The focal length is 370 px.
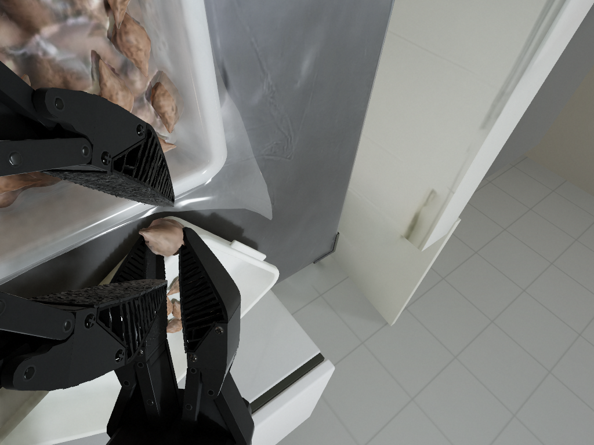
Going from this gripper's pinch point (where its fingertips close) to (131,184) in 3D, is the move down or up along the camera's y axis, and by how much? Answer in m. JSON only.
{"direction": "up", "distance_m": 0.025}

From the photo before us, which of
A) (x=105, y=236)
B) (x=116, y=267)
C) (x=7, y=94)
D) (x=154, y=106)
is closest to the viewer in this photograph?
(x=7, y=94)

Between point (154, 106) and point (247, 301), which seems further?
point (247, 301)

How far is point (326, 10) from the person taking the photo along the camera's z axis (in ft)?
1.405

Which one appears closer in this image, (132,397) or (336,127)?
(132,397)

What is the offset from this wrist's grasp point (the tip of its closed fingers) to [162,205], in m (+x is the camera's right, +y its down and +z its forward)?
(0.000, -0.019, -0.002)

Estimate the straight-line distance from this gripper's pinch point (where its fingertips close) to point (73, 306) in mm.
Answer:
75

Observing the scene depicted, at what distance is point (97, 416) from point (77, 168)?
0.634 metres

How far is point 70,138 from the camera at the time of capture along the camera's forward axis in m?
0.108

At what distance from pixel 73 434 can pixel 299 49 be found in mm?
630

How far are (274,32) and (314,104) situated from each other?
131mm

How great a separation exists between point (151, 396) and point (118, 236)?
281mm

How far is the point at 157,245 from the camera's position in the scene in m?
0.190

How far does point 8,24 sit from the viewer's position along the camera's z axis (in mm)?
244

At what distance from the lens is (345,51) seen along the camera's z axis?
1.609 ft

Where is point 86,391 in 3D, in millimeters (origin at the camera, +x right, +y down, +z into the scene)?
(-348, 280, 613)

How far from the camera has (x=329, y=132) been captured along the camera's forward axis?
583 mm

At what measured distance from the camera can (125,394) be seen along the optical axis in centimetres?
22.7

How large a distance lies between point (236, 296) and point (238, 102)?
28.6 cm

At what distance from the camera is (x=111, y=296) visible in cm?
14.0

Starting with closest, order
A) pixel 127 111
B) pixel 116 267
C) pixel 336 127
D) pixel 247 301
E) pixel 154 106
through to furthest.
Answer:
pixel 127 111, pixel 154 106, pixel 116 267, pixel 336 127, pixel 247 301

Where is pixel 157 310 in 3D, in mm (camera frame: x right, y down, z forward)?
(-65, 41, 172)

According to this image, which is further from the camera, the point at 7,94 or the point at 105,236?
the point at 105,236

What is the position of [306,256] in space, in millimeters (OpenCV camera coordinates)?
(22, 78, 833)

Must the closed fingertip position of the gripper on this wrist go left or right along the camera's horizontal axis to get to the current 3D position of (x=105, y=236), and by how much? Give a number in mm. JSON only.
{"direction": "left", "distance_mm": 157}

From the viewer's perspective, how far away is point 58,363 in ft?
0.353

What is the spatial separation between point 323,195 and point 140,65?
17.60 inches
